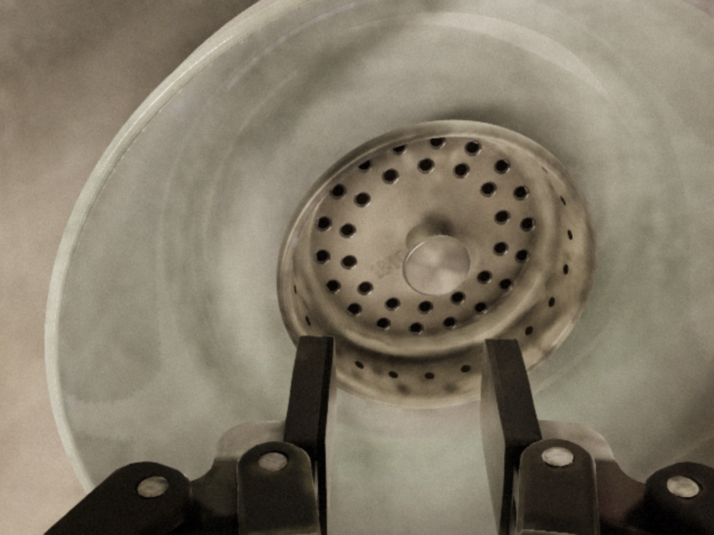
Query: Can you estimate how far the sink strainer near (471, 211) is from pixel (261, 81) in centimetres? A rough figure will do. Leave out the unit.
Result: 7
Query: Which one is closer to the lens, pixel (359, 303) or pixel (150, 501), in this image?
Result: pixel (150, 501)
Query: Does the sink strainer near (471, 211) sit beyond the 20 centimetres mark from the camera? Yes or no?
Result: yes
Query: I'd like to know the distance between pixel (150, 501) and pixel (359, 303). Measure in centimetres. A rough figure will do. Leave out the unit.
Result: 12
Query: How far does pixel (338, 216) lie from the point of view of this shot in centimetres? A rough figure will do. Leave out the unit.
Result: 24
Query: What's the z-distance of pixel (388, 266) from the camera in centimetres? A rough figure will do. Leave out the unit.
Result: 25
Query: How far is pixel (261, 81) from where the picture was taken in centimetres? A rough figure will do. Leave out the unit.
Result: 22
